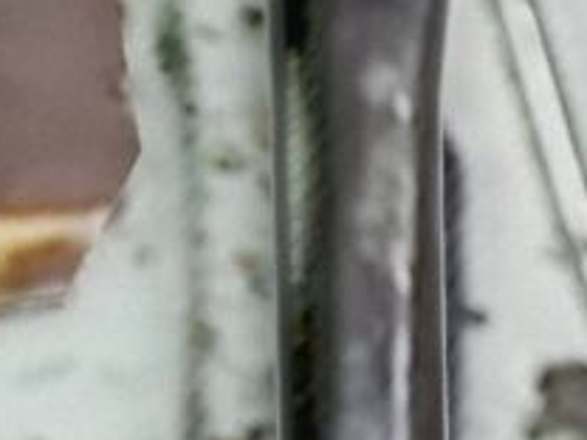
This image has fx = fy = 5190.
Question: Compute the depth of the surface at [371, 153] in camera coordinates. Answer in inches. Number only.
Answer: 19.7

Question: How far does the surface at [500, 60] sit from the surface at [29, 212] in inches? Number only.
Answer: 2.0

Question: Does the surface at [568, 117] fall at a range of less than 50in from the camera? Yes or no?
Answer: yes

